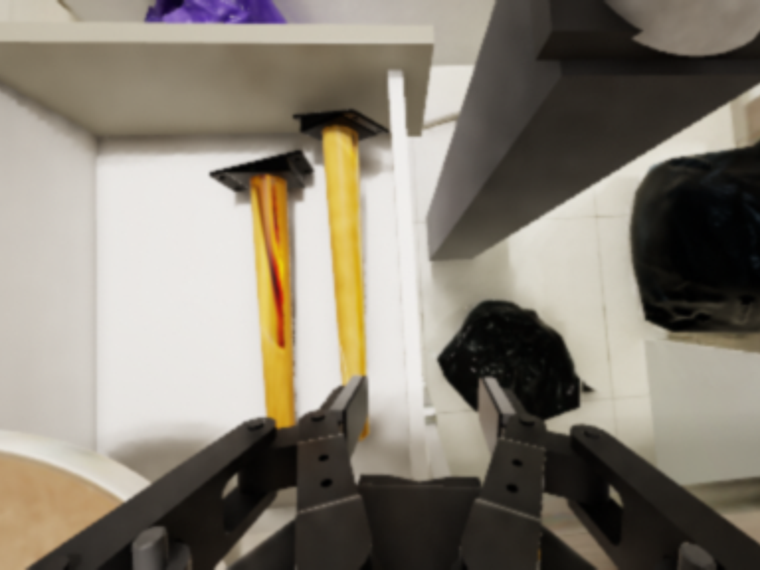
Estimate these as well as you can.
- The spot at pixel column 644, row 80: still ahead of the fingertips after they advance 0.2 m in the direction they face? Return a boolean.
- False
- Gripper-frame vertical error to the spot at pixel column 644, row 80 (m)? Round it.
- Up by 0.18 m.
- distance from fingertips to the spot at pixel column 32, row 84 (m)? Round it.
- 0.39 m.
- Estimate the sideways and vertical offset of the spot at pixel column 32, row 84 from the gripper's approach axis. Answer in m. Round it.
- Left by 0.32 m, up by 0.21 m.
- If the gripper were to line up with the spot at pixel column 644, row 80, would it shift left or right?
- Right.
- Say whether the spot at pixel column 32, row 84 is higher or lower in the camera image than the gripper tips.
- Higher.
